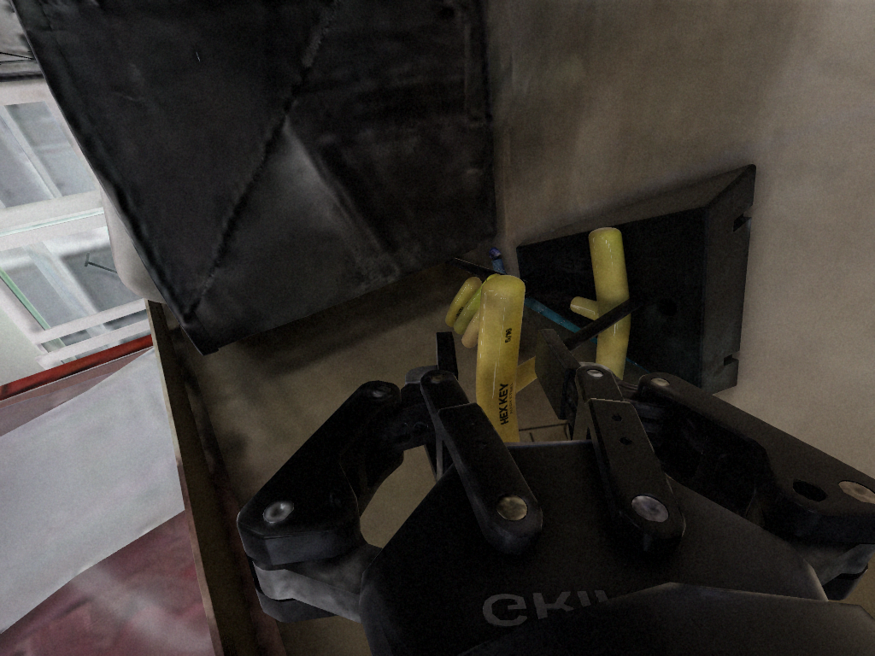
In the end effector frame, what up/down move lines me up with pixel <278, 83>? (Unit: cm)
12.8 up
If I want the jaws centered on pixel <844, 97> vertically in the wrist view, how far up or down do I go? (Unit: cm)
10.6 up
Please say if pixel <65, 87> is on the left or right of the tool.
left
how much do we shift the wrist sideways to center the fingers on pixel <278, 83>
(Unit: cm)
13.2 left
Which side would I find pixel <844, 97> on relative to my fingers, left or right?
right
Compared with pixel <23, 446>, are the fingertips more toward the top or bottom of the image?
top
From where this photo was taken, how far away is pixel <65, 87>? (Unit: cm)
22.1
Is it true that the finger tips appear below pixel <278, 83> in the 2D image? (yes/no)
yes
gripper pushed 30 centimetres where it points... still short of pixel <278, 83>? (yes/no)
no
